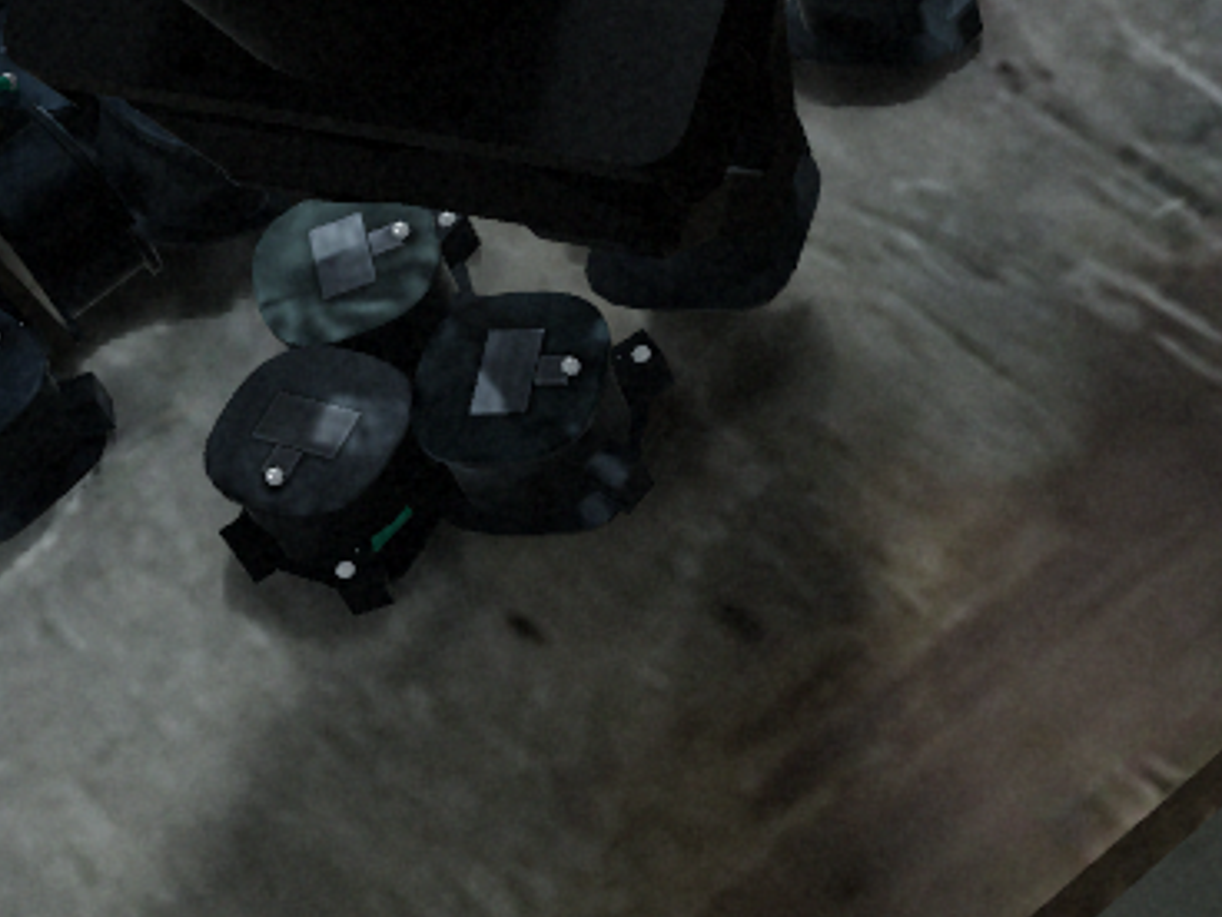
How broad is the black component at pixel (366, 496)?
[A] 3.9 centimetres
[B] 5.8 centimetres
A
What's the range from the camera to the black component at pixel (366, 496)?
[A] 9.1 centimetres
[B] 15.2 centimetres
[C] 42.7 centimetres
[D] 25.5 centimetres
C
